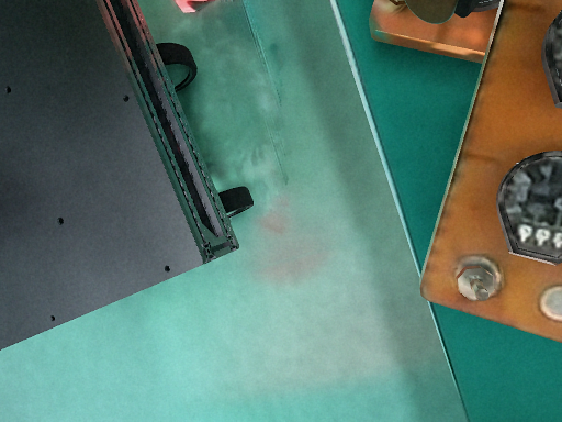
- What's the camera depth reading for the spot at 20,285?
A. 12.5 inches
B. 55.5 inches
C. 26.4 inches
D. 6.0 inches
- C. 26.4 inches
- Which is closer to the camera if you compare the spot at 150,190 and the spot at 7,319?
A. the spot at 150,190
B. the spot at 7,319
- A. the spot at 150,190
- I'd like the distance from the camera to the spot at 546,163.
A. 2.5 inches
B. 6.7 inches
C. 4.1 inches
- C. 4.1 inches
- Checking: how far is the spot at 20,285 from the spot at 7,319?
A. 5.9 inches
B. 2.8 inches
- B. 2.8 inches
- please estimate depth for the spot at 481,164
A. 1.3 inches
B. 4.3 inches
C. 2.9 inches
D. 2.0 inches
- B. 4.3 inches
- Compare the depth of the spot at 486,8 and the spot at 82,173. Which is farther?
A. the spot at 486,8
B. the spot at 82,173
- B. the spot at 82,173
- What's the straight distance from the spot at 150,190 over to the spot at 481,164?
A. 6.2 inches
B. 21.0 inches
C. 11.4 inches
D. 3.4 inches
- B. 21.0 inches
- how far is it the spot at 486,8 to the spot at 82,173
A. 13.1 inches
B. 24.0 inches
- B. 24.0 inches
